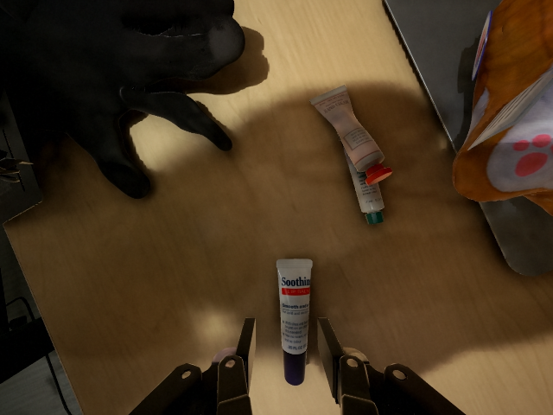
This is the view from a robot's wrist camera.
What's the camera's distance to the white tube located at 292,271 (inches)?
5.6 inches
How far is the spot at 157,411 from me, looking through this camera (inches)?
2.6 inches
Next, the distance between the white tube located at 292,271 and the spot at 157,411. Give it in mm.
96 millimeters
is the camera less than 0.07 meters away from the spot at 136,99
no
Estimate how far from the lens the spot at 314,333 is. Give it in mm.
147 millimeters
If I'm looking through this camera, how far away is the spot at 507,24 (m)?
0.092 meters
